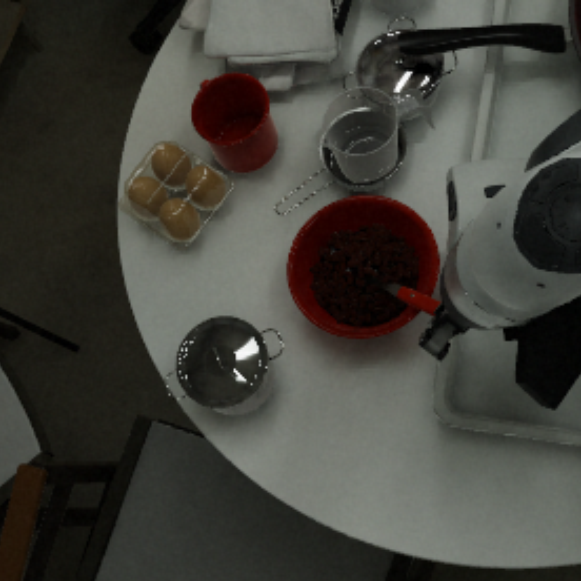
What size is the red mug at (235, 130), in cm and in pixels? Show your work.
True span ~ 11.0 cm
Edge pixels: (221, 76), (246, 172)
Apparent span = sqrt((246 - 221)**2 + (172 - 76)**2) = 99 px
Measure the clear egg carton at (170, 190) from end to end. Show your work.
True span ~ 10.3 cm
Edge pixels: (136, 166), (211, 218)
Apparent span = sqrt((211 - 136)**2 + (218 - 166)**2) = 91 px
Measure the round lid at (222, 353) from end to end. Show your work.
True span ~ 10.0 cm
Edge pixels: (222, 315), (222, 407)
Apparent span = 407 - 315 = 92 px
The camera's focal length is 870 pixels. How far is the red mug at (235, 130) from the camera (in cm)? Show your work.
Distance from the camera = focal length * true span / apparent span = 870 * 11.0 / 99 = 96.7 cm
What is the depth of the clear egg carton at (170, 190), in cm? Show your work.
Distance from the camera = focal length * true span / apparent span = 870 * 10.3 / 91 = 98.5 cm
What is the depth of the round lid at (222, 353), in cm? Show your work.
Distance from the camera = focal length * true span / apparent span = 870 * 10.0 / 92 = 94.6 cm
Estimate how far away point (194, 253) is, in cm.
103.0
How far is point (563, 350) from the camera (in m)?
0.680
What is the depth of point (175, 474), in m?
1.288
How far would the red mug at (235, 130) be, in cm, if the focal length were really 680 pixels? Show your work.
Distance from the camera = focal length * true span / apparent span = 680 * 11.0 / 99 = 75.6 cm
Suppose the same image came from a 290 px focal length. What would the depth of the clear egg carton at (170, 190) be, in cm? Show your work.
Distance from the camera = focal length * true span / apparent span = 290 * 10.3 / 91 = 32.8 cm
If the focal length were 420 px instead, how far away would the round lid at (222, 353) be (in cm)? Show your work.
Distance from the camera = focal length * true span / apparent span = 420 * 10.0 / 92 = 45.7 cm
